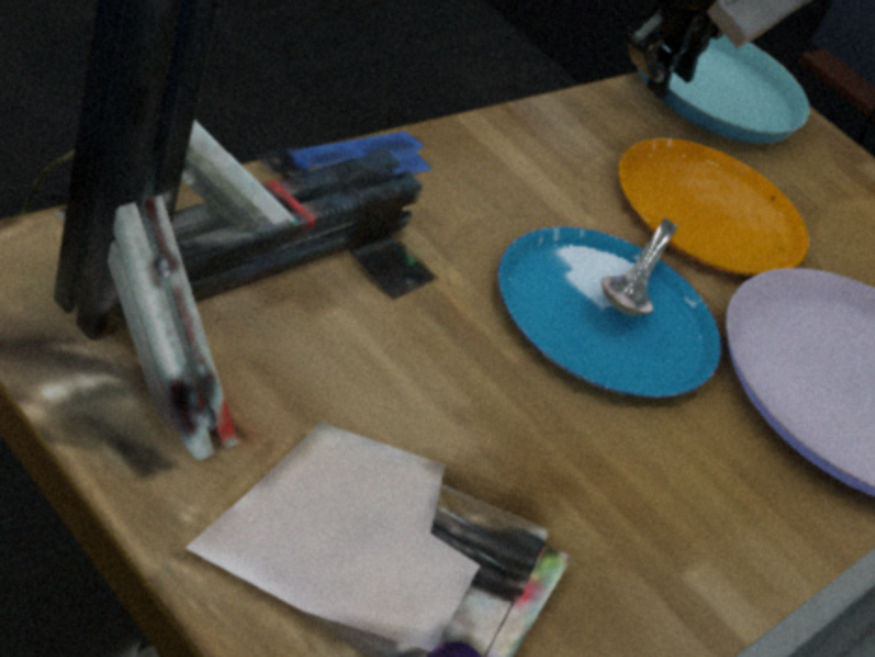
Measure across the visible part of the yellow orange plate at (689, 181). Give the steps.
Real size: about 17.8 cm
Opposite edges: (619, 161), (805, 254)
Apparent size = sqrt((805 - 619)^2 + (254 - 161)^2) = 208 px
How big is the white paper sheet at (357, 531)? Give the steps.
Real size: about 13.4 cm
Opposite edges: (246, 493), (475, 572)
Apparent size = sqrt((475 - 246)^2 + (572 - 493)^2) = 242 px
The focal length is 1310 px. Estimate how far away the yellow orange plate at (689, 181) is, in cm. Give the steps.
Distance from the camera = focal length * real size / apparent size = 1310 * 17.8 / 208 = 112.1 cm
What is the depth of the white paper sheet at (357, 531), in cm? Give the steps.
Distance from the camera = focal length * real size / apparent size = 1310 * 13.4 / 242 = 72.5 cm
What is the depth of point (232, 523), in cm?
70.8
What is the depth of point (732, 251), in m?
1.092
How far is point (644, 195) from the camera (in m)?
1.107
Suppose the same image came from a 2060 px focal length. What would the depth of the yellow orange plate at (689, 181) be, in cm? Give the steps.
Distance from the camera = focal length * real size / apparent size = 2060 * 17.8 / 208 = 176.3 cm
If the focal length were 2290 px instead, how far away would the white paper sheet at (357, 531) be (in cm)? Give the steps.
Distance from the camera = focal length * real size / apparent size = 2290 * 13.4 / 242 = 126.8 cm
